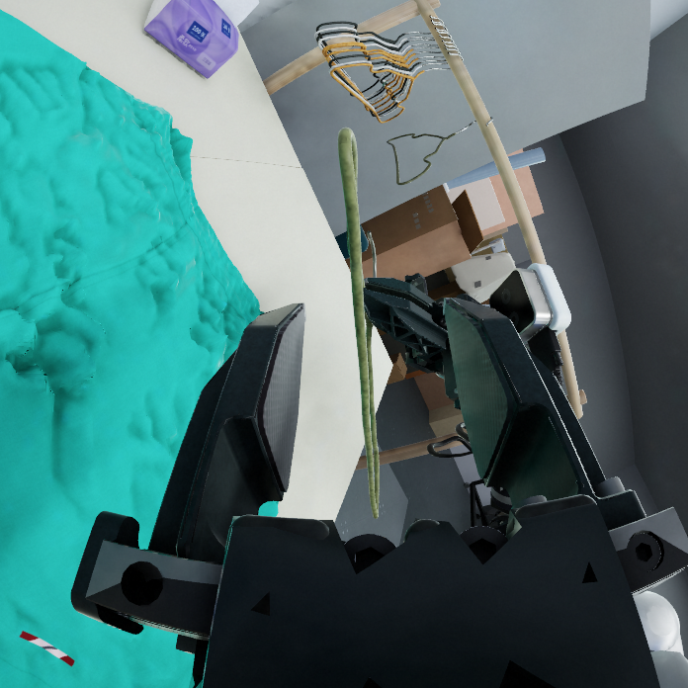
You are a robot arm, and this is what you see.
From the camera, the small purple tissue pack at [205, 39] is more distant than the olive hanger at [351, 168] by 215 mm.
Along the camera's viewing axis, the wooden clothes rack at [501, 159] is 519 mm out.
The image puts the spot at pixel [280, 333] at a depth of 79 mm.
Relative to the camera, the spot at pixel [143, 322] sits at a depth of 227 mm.
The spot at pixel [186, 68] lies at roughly 343 mm from the camera.
